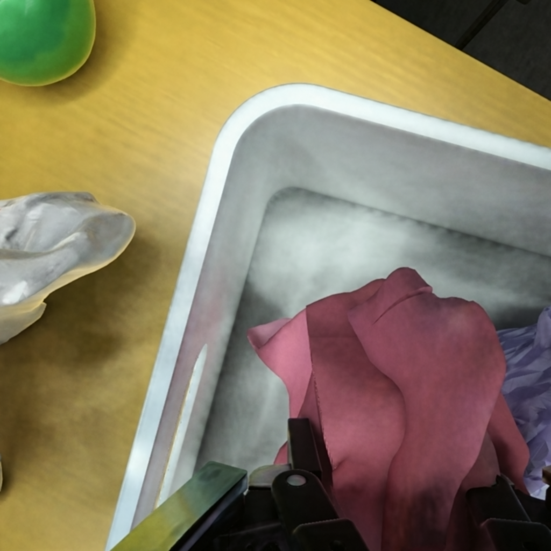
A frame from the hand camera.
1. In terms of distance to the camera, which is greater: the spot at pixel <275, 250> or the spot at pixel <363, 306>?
spot at pixel <275, 250>
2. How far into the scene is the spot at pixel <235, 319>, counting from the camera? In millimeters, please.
305
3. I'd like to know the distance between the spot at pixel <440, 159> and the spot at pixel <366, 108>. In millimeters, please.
34
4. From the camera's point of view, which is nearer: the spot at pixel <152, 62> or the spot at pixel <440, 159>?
spot at pixel <440, 159>
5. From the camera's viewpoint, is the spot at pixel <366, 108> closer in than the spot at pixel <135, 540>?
no
